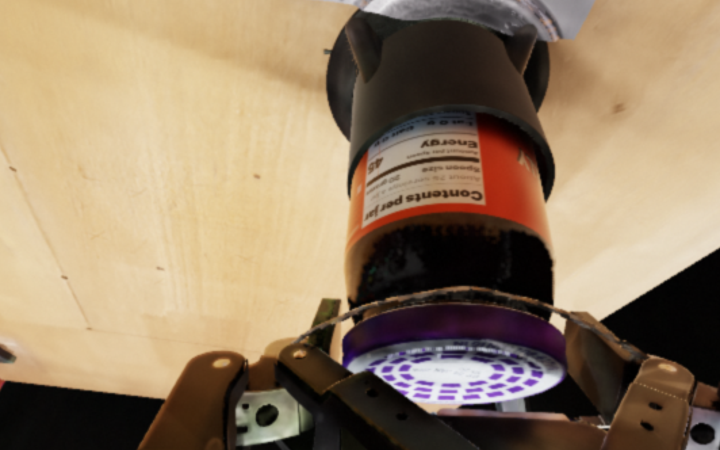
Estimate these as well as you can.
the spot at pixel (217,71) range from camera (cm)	20.7
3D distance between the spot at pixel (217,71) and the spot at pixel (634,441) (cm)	20.9
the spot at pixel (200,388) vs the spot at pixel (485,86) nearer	spot at pixel (200,388)
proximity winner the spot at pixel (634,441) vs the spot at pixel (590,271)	spot at pixel (634,441)
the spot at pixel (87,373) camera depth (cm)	54.7
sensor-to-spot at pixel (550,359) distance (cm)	10.7
